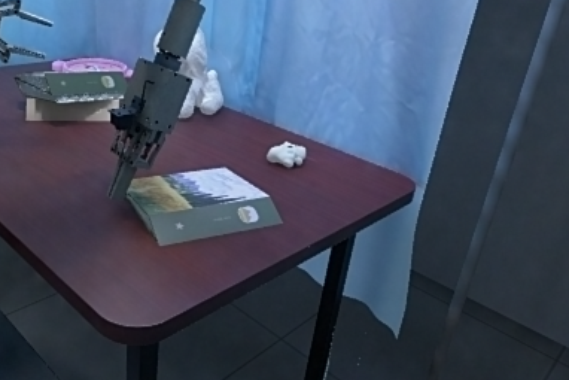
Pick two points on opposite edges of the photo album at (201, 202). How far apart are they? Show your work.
True size ≈ 18.9 cm
Endpoints: (137, 214), (262, 191)
Size in pixels = √((262 - 137)² + (214 - 191)²) = 127 px
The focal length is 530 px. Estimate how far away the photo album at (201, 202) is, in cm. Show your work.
Distance = focal length · true size / size in pixels = 530 · 18.9 / 127 = 78.9 cm
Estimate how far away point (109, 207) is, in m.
0.750
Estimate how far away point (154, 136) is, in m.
0.699
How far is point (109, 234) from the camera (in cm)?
68.6
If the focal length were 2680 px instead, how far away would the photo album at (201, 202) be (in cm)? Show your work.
Distance = focal length · true size / size in pixels = 2680 · 18.9 / 127 = 398.8 cm
